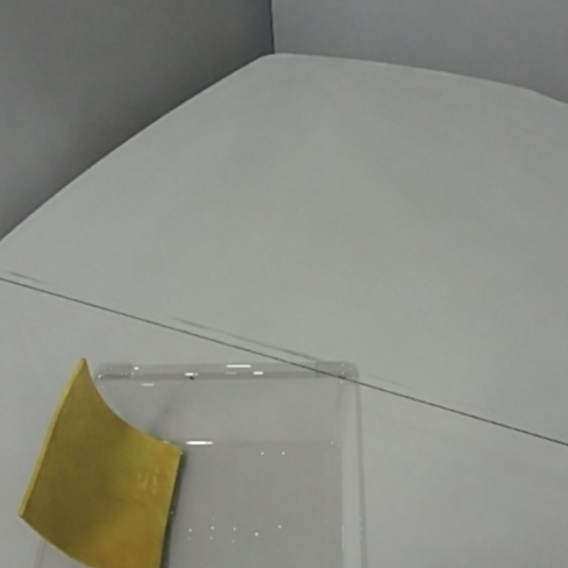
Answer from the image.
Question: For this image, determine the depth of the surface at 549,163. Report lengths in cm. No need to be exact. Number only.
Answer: 52

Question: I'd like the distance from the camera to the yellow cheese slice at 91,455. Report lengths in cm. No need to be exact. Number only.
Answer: 24

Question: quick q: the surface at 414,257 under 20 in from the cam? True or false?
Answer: True.

